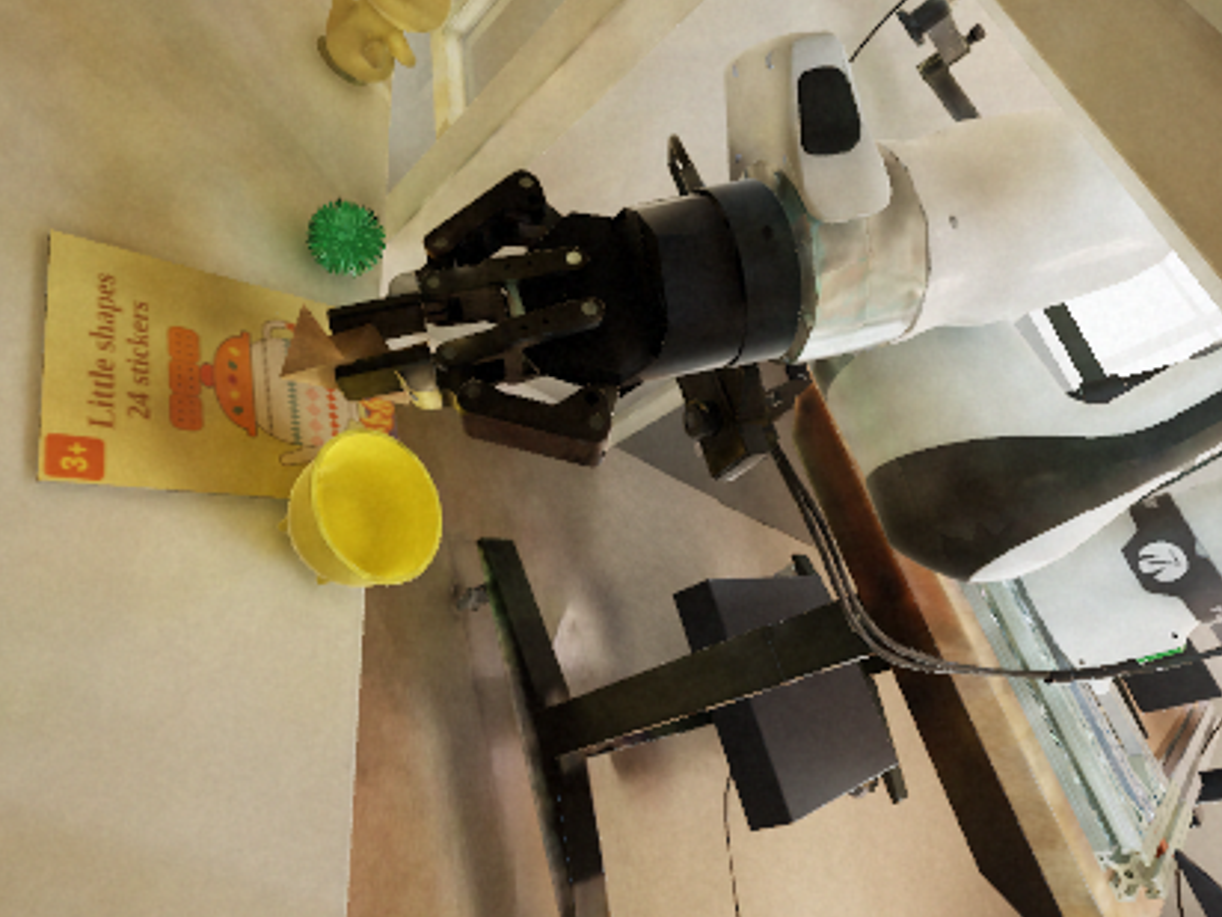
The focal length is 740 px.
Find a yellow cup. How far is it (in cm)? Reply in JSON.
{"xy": [366, 488], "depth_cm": 32.0}
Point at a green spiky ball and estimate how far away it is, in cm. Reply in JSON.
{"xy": [342, 244], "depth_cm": 36.3}
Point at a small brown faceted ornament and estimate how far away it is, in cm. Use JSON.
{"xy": [351, 345], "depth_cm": 29.1}
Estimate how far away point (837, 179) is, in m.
0.274
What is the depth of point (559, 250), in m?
0.301
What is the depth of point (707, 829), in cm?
140.7
